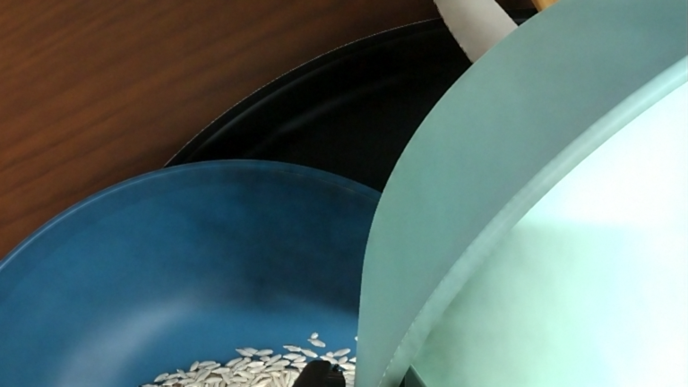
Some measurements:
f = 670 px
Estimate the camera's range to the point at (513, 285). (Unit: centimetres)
Approx. 12.0 cm

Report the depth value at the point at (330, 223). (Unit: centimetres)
Approx. 22.8 cm

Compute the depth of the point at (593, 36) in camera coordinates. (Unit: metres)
Approx. 0.068 m

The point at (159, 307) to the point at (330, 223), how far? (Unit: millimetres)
Approx. 74 mm

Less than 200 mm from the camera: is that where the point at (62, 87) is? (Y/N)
N

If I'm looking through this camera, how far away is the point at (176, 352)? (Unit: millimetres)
Approx. 247 mm

